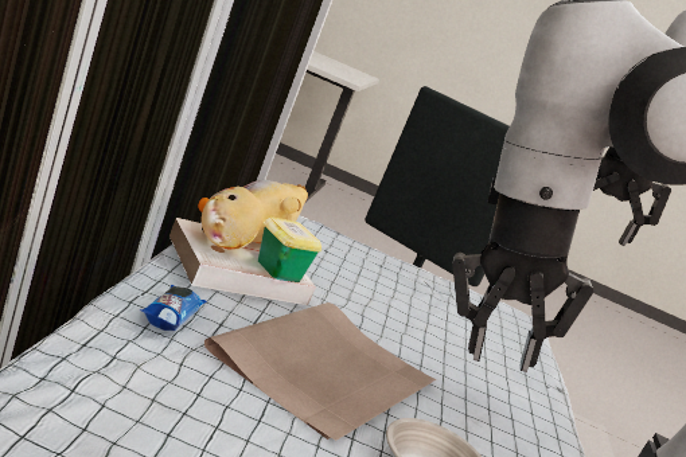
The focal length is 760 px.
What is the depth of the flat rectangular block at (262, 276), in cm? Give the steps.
True size ≈ 23.9 cm
Edges: (173, 246), (313, 294)
Size in pixels = √((313 − 173)² + (294 − 246)²) = 148 px
Distance from the camera = focal length × true size / size in pixels = 760 × 23.9 / 148 = 122.7 cm
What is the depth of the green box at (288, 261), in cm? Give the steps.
True size ≈ 8.6 cm
Edges: (259, 247), (306, 270)
Size in pixels = √((306 − 259)² + (270 − 247)²) = 52 px
Distance from the camera = focal length × true size / size in pixels = 760 × 8.6 / 52 = 125.7 cm
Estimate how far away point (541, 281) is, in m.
0.71
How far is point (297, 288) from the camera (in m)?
1.21
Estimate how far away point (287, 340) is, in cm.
106.8
